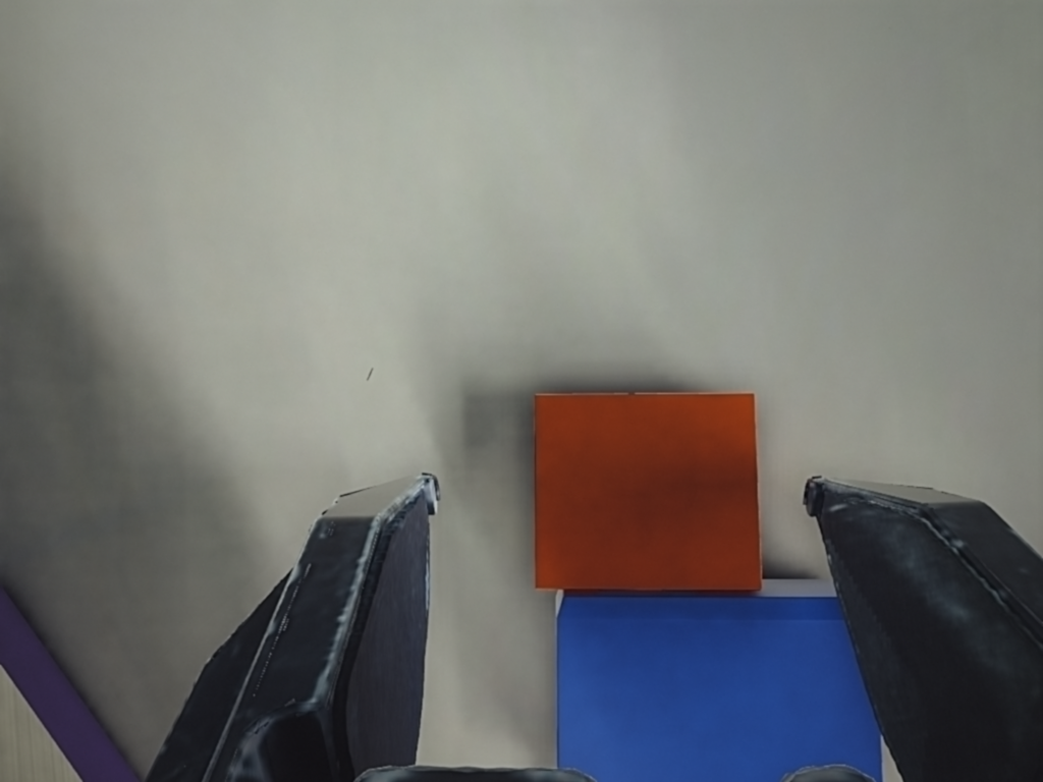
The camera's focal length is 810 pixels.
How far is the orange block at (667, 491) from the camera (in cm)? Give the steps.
Physical span ≈ 3.2 cm
Edge pixels: (534, 491), (758, 491)
Span in pixels = 758 - 534 = 224 px
Distance = focal length × physical span / span in pixels = 810 × 3.2 / 224 = 11.6 cm
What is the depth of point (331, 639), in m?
0.06
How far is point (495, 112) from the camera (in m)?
0.14
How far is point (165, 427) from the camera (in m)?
0.14
